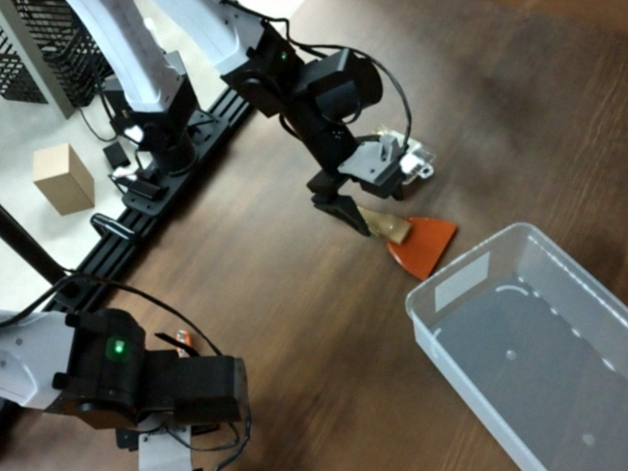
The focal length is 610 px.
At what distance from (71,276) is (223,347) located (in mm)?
339

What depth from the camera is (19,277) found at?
1.80 metres

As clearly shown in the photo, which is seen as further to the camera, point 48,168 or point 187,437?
point 48,168

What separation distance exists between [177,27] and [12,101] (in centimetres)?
67.0

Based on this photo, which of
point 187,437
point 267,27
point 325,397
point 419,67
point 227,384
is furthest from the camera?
point 419,67

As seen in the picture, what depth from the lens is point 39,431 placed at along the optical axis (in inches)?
29.67

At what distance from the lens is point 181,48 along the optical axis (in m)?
2.27

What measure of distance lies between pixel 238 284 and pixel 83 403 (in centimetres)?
38.1

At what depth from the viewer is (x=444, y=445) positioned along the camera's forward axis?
0.69 m

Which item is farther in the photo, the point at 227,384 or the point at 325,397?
the point at 325,397

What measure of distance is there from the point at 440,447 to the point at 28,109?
2039 millimetres

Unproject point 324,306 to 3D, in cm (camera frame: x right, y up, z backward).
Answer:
(1.4, -9.3, -79.6)

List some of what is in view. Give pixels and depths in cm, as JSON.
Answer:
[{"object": "orange scraper", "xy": [425, 236], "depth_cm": 82.5}]

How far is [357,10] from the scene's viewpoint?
43.73 inches

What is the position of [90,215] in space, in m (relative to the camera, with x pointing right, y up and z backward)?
(-0.698, 0.063, -1.891)

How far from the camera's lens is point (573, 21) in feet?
3.35

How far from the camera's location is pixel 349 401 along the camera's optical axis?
72.5 cm

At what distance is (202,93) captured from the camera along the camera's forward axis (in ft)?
6.96
